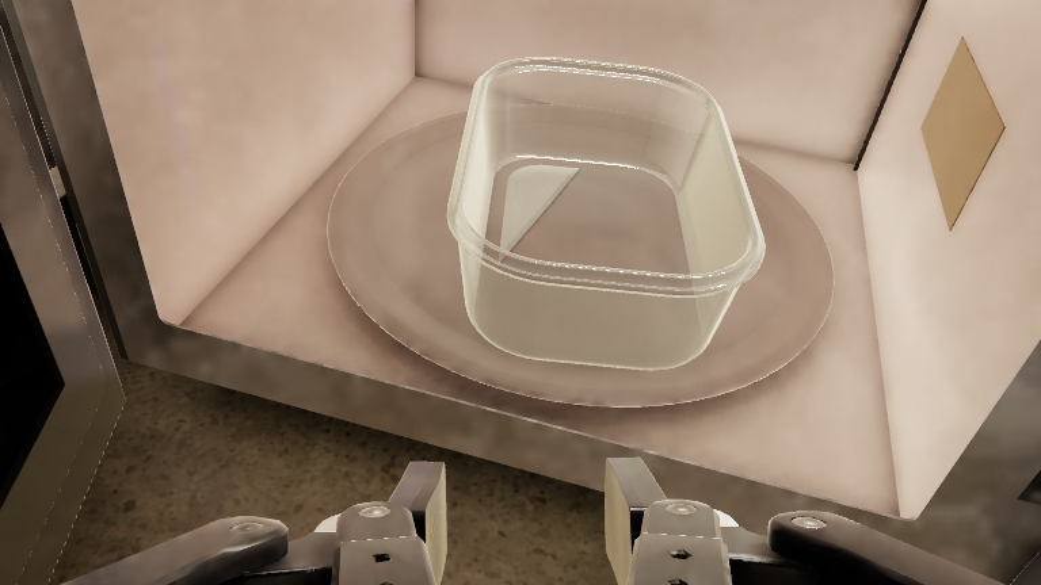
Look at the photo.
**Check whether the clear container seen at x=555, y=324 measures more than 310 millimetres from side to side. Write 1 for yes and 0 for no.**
0

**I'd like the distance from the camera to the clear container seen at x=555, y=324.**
It's roughly 318 millimetres from the lens.

